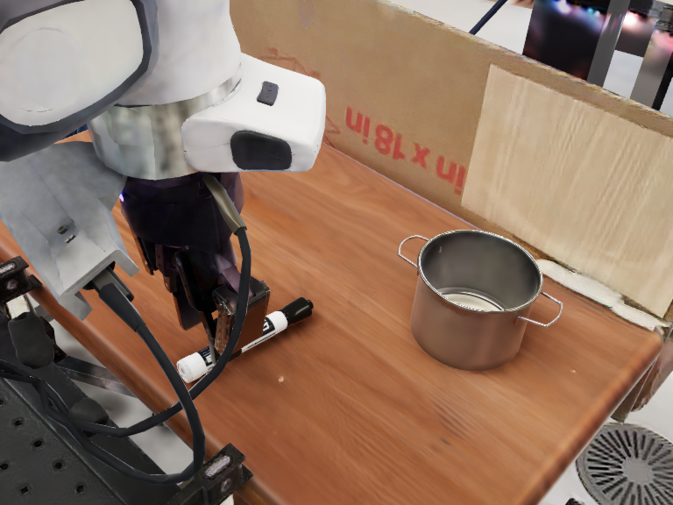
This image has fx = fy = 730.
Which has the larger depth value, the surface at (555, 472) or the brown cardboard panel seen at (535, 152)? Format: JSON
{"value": "brown cardboard panel seen at (535, 152)"}
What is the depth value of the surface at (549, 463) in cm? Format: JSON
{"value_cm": 51.2}
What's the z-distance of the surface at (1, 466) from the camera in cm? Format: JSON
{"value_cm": 49.4}
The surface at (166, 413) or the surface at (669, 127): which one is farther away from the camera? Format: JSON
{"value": "surface at (669, 127)"}
